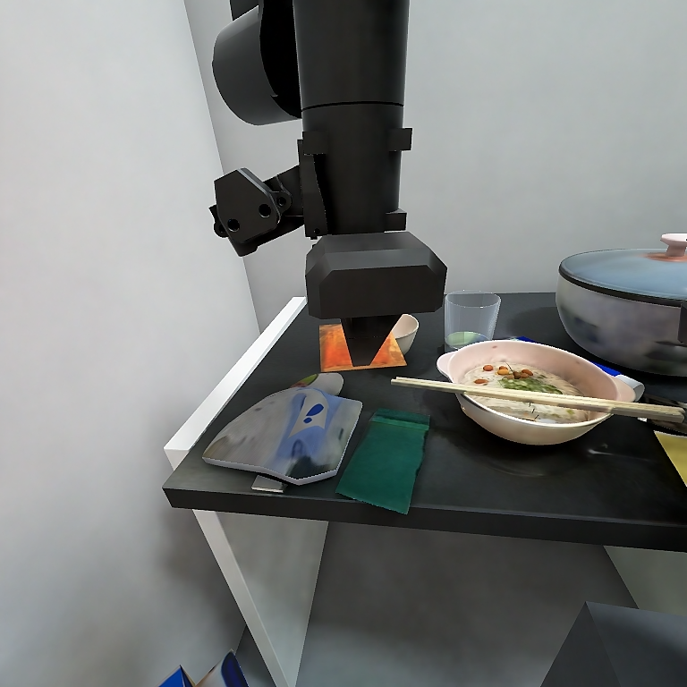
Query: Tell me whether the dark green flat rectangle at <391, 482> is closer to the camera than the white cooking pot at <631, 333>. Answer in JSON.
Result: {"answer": true}
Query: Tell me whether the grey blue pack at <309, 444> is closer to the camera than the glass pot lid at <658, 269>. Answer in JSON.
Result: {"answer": true}
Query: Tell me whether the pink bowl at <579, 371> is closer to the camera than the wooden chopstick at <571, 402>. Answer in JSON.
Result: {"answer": false}
